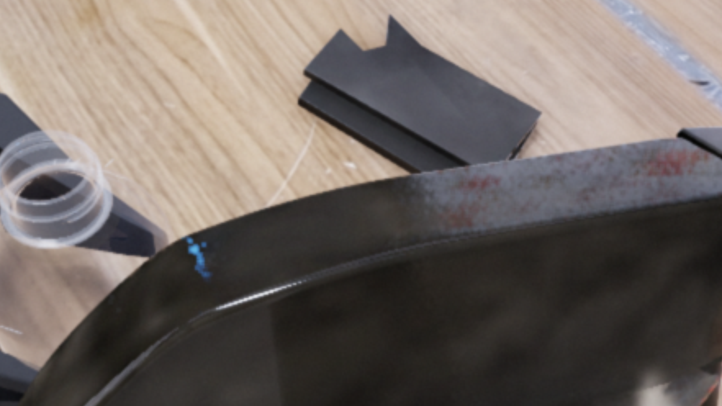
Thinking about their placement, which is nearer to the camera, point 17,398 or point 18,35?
point 17,398

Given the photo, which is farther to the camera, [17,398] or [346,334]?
[17,398]

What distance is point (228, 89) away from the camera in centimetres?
43.6

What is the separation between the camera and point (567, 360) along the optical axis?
0.261 feet

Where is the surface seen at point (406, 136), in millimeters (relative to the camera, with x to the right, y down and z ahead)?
(24, -35, 423)

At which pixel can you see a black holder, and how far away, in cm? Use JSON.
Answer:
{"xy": [429, 131], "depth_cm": 42.0}

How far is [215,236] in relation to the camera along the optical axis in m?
0.076

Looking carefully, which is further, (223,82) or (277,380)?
(223,82)

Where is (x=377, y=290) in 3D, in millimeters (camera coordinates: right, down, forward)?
(1, 8, 70)

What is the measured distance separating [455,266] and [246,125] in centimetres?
36.1

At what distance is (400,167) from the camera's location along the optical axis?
41.9cm

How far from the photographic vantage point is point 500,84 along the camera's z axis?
463 mm

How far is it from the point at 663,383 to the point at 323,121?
35.6 centimetres

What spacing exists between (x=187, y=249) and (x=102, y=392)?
15mm

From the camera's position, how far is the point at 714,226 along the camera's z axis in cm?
7.9

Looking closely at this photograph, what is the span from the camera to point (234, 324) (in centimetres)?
6.7

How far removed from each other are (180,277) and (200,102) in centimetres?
36.8

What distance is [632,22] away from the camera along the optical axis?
50.9 cm
